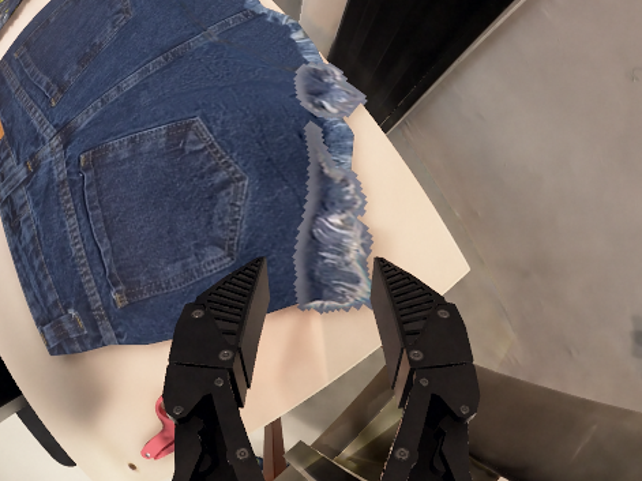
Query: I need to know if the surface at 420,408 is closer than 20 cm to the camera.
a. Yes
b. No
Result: a
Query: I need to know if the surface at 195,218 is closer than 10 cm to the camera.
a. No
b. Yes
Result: a
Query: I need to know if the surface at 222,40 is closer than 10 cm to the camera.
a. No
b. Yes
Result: a
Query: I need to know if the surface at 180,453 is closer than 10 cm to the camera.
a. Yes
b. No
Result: a
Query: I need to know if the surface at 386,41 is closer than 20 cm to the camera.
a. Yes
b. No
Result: b
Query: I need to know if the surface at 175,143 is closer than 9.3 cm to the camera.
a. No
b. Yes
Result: a
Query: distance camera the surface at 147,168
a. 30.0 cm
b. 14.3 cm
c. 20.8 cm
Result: c
